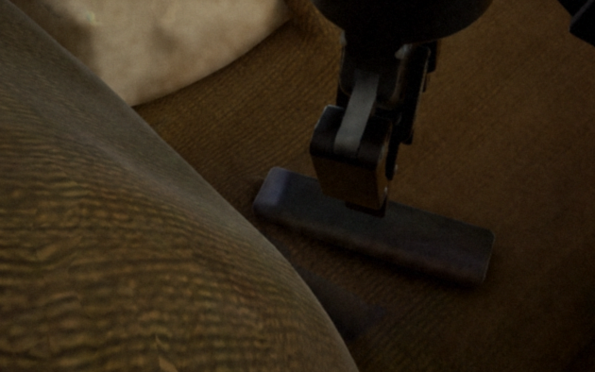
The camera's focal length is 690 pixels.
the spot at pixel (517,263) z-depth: 425 millimetres
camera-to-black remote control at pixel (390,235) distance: 423 millimetres
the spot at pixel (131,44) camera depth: 498 millimetres
